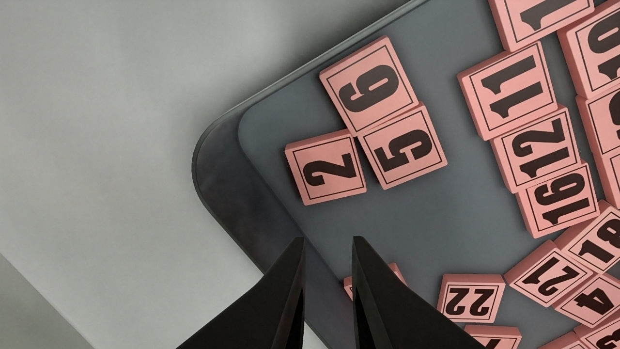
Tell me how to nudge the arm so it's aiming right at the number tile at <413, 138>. right 1.4 inches, up 0.4 inches
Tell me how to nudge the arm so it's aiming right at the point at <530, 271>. right 4.1 inches, down 2.3 inches
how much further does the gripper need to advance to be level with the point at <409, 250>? approximately 2.6 inches
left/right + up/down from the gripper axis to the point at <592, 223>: right 4.9 inches, down 1.2 inches
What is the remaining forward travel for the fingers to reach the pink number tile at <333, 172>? approximately 2.3 inches
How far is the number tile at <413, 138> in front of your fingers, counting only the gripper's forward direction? approximately 2.3 inches
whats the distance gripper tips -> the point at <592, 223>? approximately 5.5 inches
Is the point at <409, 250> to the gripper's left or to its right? right
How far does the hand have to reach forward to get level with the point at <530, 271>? approximately 2.3 inches
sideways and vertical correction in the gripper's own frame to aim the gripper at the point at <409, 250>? right 1.7 inches, down 2.1 inches
